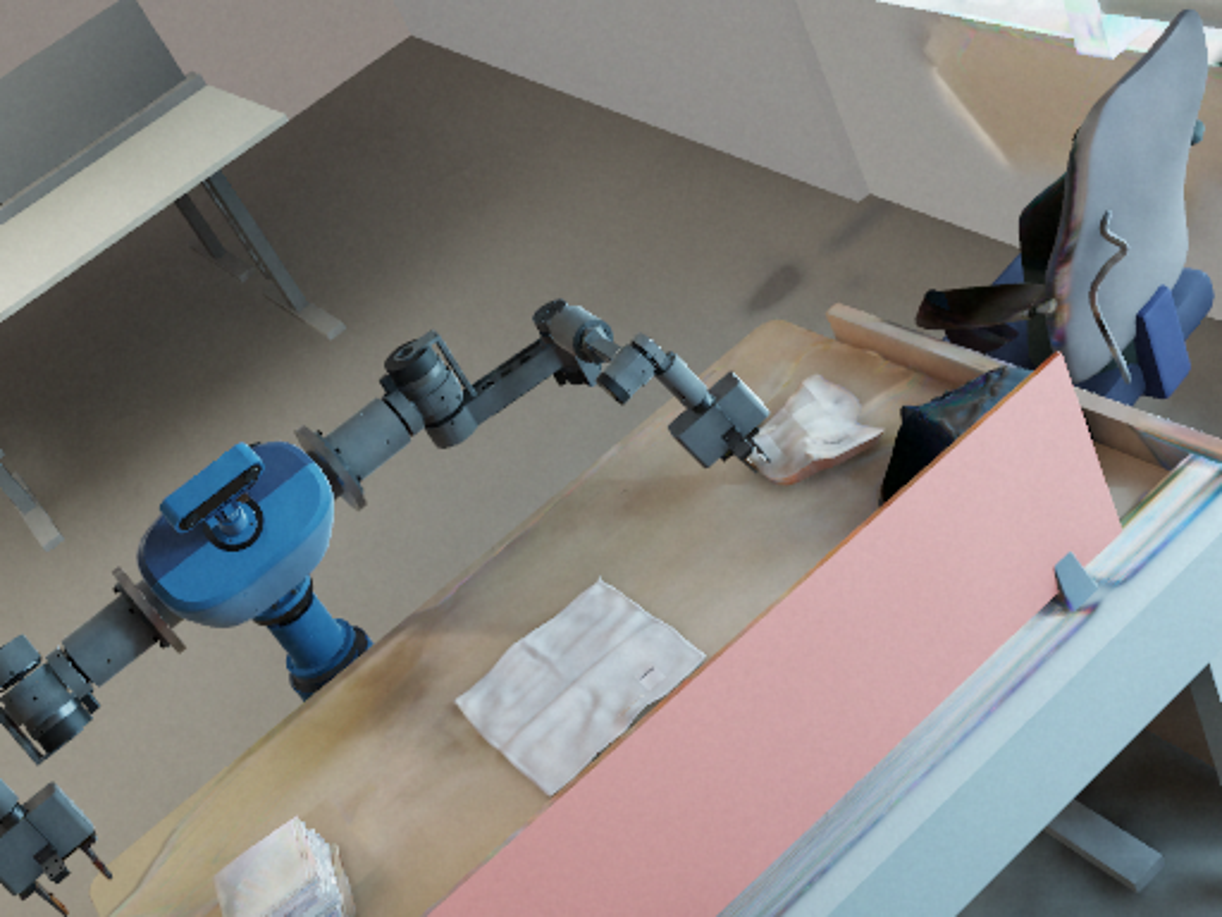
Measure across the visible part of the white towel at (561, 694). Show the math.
Physical size ≈ 30.3 cm
Endpoints: (499, 750), (649, 616)
Size in the image = √((649 − 499)² + (750 − 616)²) = 201 px
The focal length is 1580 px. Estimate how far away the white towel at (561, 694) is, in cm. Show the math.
Distance from the camera = focal length × physical size ÷ size in the image = 1580 × 30.3 ÷ 201 = 238.2 cm
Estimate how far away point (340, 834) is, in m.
2.33
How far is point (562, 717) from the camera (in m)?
2.31
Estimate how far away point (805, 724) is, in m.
1.82
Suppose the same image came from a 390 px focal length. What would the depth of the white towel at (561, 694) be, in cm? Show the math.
Distance from the camera = focal length × physical size ÷ size in the image = 390 × 30.3 ÷ 201 = 58.8 cm
